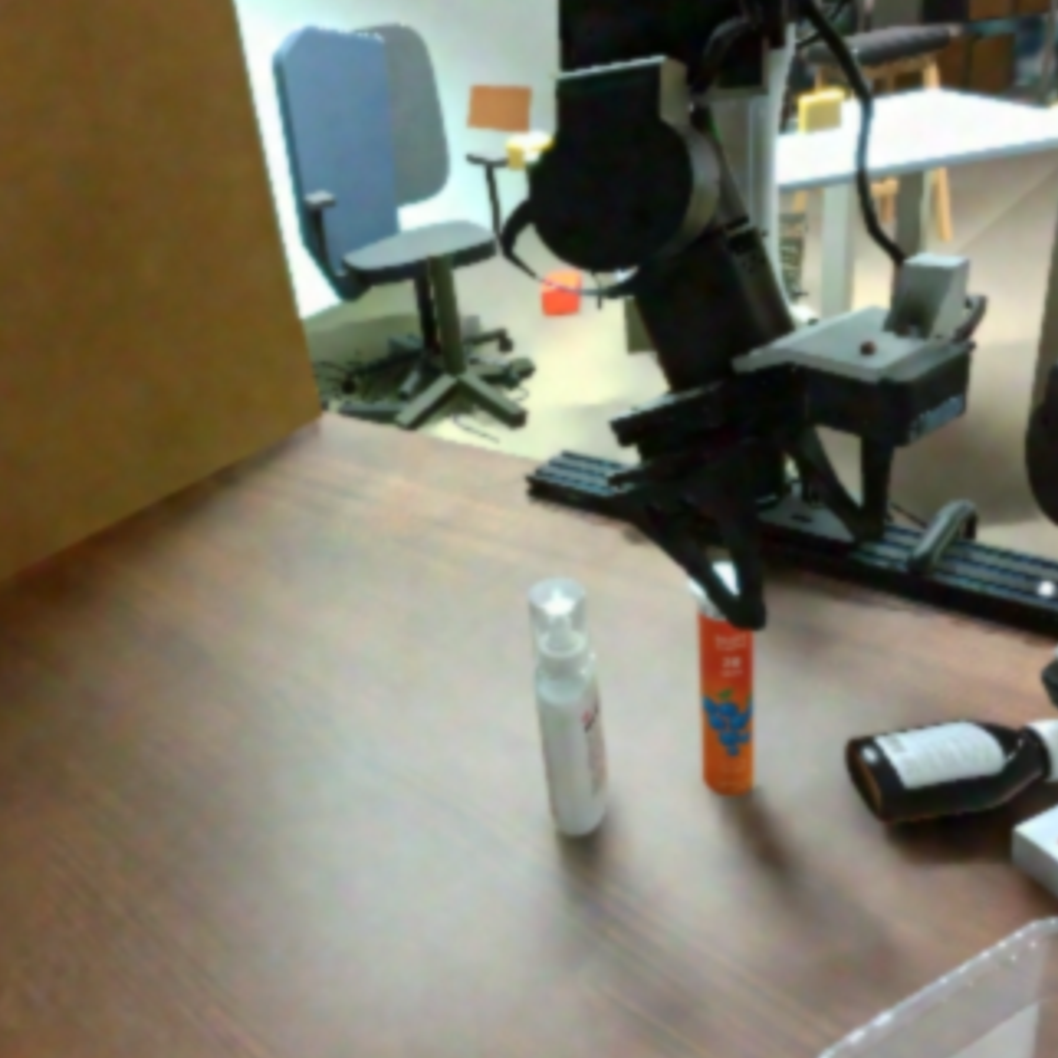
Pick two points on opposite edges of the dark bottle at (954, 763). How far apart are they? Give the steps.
Physical span ≈ 4.8 cm
Endpoints: (948, 720), (961, 811)
Span in the image = √((961 - 948)² + (811 - 720)²) = 92 px
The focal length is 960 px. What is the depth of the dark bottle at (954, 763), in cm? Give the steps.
Depth = focal length · physical span / span in the image = 960 · 4.8 / 92 = 50.1 cm
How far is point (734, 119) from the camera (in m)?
0.601
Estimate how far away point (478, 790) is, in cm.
57.9
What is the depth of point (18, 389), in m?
0.901
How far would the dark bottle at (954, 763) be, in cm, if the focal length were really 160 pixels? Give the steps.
Depth = focal length · physical span / span in the image = 160 · 4.8 / 92 = 8.3 cm
